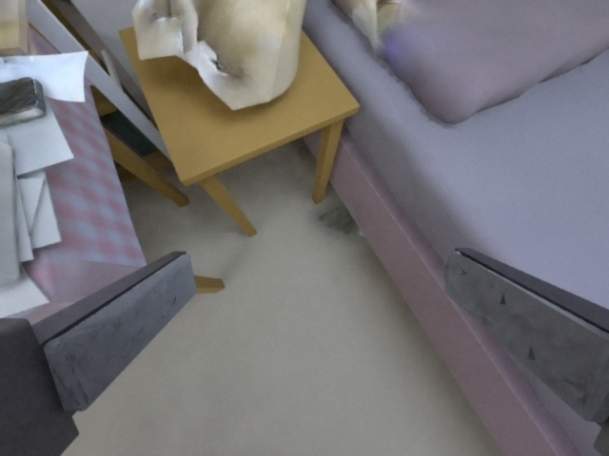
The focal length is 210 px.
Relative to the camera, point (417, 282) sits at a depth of 66.7 centimetres.
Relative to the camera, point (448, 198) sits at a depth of 45.4 centimetres.
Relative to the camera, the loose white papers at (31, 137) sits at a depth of 27.1 centimetres.
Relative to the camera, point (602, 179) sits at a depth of 45.5 centimetres.
